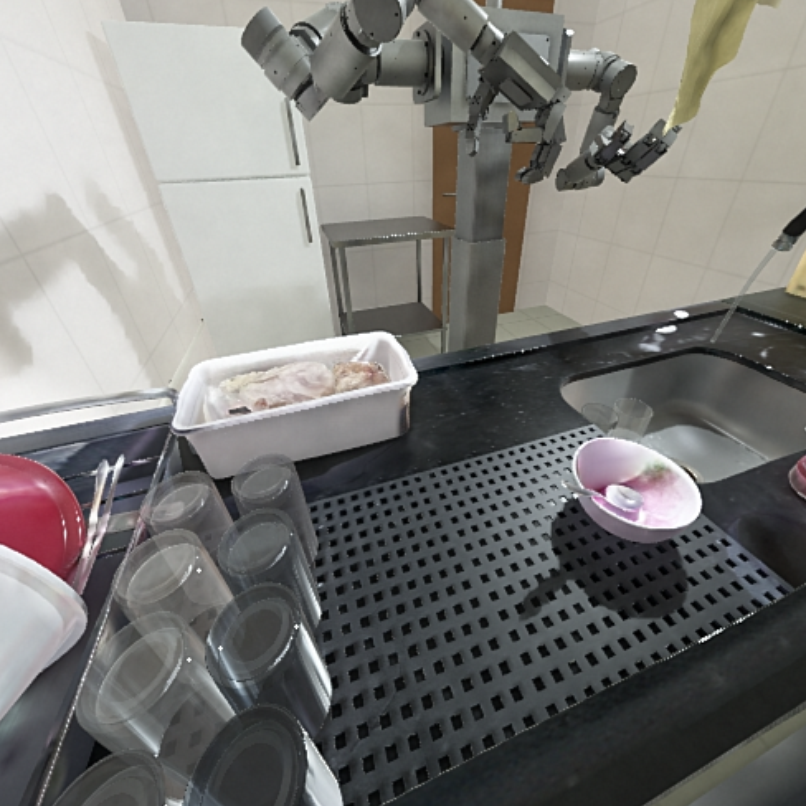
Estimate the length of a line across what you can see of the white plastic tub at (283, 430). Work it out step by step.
True size ≈ 32.4 cm
Opposite edges: (171, 429), (416, 373)
Size in pixels = √((416 - 171)² + (429 - 373)²) = 251 px
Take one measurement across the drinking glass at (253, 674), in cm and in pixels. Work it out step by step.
True size ≈ 7.4 cm
Opposite edges: (218, 689), (318, 647)
Size in pixels = √((318 - 218)² + (689 - 647)²) = 108 px
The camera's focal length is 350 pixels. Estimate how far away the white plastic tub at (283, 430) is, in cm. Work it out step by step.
Distance from the camera = focal length · true size / size in pixels = 350 · 32.4 / 251 = 45.2 cm
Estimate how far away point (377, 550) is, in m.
0.40
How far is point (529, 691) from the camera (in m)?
0.29
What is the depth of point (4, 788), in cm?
25.2
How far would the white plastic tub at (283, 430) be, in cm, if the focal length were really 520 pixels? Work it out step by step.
Distance from the camera = focal length · true size / size in pixels = 520 · 32.4 / 251 = 67.1 cm
